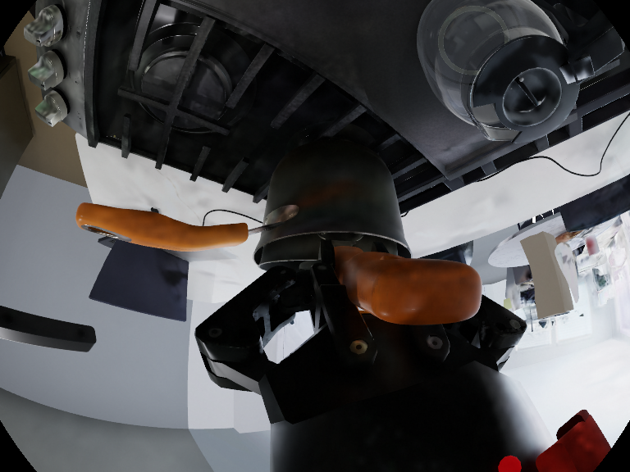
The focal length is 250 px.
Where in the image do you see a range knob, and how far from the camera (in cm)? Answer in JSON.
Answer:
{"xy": [57, 114], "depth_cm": 18.5}

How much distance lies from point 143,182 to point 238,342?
0.464 m

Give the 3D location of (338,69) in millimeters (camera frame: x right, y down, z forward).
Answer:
(22, -155, 198)

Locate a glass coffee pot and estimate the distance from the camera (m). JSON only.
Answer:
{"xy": [479, 44], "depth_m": 0.093}

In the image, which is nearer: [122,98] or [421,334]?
[421,334]

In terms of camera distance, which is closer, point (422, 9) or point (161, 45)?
point (422, 9)

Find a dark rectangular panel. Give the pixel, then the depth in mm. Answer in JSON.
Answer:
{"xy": [122, 270], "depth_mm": 515}

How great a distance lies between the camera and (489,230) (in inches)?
22.65

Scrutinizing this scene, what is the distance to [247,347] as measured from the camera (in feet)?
0.236

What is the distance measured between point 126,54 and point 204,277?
104.1 centimetres

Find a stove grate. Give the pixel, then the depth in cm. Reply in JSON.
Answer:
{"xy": [174, 107], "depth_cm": 22.5}

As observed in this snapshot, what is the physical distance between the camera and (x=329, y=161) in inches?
10.06

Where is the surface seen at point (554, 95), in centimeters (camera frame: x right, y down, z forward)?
(16.1, -9.5, 9.5)

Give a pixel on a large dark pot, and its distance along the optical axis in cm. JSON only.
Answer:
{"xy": [355, 195], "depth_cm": 23.8}

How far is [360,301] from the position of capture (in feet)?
0.209

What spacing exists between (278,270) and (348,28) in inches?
7.81

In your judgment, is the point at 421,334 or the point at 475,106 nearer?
the point at 421,334

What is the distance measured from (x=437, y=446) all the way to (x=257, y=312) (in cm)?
7.9

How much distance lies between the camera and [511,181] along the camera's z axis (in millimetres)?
370

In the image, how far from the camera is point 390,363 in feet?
0.230

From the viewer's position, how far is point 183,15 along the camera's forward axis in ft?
0.527

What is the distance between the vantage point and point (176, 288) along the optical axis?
69.0 centimetres
